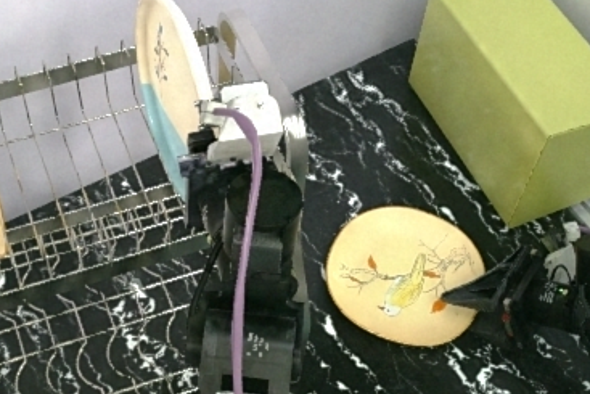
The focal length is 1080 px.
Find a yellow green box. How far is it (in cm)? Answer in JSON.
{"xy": [568, 110], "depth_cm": 132.2}
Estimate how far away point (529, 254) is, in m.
1.322
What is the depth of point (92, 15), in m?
1.277
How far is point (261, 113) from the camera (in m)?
0.847
